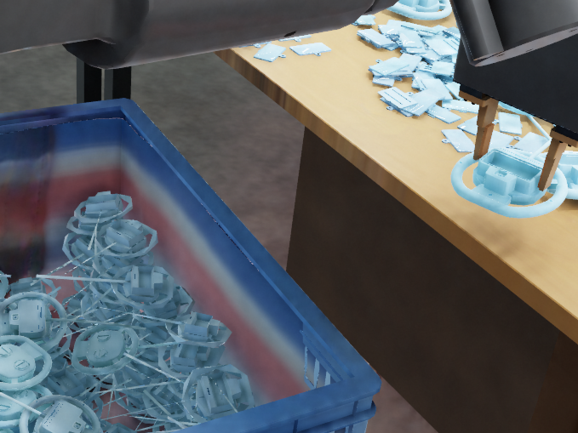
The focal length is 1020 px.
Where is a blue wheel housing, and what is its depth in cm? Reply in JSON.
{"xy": [503, 172], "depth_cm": 91.5}
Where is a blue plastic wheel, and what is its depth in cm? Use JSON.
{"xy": [52, 423], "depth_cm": 131.7}
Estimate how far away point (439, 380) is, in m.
1.797
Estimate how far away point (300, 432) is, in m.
1.228
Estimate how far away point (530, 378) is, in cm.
160.0
